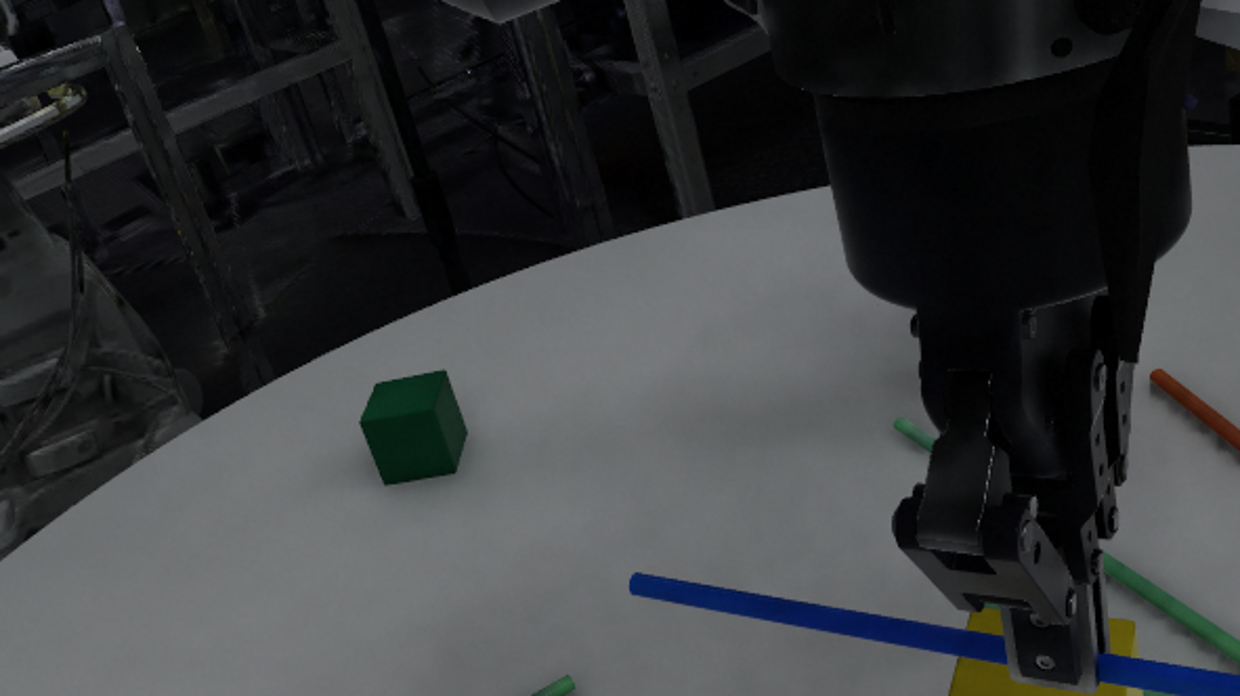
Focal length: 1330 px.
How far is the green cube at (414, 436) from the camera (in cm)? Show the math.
Physical size: about 6.7 cm
Edge pixels: (403, 377), (423, 478)
Size in pixels = sqrt((423 - 403)^2 + (478 - 377)^2) = 103 px
Depth = focal length * physical size / size in pixels = 1330 * 6.7 / 103 = 86.5 cm
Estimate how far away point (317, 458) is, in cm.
90.4
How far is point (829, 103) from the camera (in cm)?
28.2
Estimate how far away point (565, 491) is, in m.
0.77
